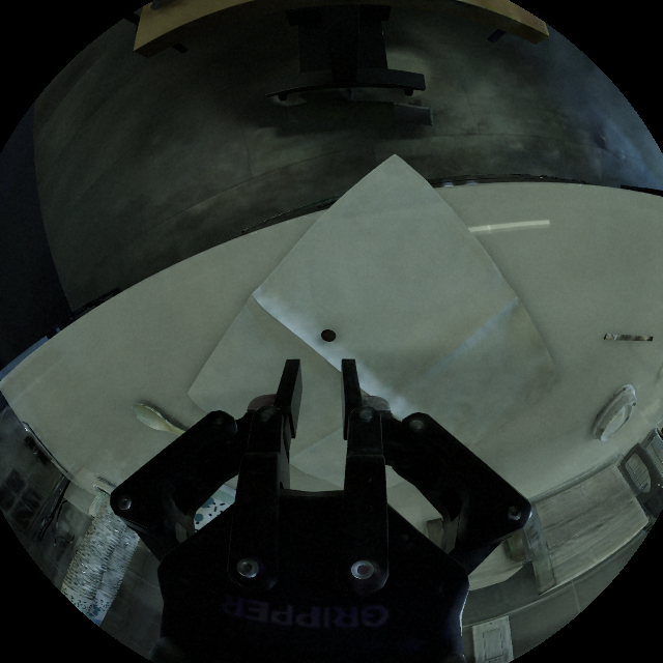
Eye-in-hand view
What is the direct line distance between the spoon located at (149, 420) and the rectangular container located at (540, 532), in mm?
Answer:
599
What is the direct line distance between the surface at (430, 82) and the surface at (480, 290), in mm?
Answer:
1088
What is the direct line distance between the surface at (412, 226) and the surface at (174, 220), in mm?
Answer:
1184
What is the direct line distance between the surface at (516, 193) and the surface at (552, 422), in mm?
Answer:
244
